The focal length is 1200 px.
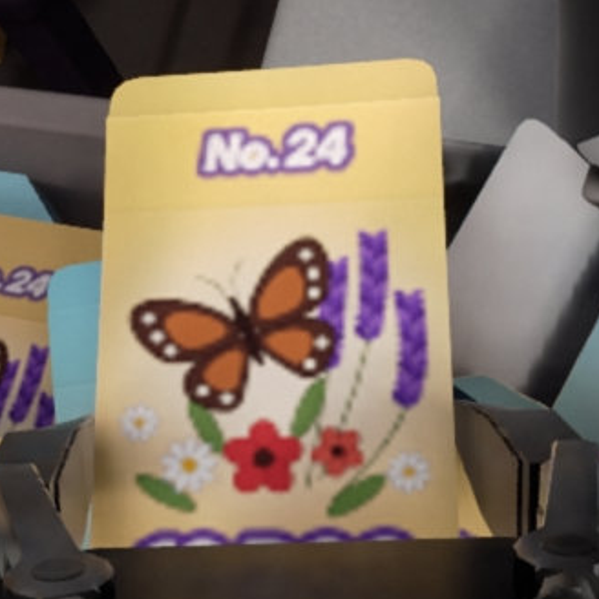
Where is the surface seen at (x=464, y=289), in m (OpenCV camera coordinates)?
(0.037, -0.002, 0.272)

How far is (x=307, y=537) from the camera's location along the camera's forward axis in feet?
0.685

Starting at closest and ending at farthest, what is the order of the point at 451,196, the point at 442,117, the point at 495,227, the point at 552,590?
the point at 552,590 < the point at 495,227 < the point at 451,196 < the point at 442,117

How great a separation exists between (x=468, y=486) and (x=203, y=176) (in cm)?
8.9

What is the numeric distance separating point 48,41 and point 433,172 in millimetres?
566

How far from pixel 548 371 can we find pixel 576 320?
0.048 ft

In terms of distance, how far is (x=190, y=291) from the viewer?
22.5 centimetres

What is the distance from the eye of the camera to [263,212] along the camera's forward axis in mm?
229

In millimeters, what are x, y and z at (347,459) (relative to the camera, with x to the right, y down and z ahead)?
(9, 28, 213)

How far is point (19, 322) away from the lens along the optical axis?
32.0 cm

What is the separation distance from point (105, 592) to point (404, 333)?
0.365 ft

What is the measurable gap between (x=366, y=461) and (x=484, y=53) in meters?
0.688

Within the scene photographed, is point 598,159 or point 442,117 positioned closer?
point 598,159

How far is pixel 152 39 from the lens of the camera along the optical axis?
1.222 metres

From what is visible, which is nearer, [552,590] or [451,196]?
[552,590]

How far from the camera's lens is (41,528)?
130mm

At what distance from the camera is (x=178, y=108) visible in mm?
237

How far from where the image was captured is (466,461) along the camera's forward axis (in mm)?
216

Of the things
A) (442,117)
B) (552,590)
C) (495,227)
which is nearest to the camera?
(552,590)

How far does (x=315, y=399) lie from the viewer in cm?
21.7

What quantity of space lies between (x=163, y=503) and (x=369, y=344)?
4.7 centimetres

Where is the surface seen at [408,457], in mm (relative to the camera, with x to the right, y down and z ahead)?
(19, 28, 212)

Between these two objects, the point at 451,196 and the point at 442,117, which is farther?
the point at 442,117
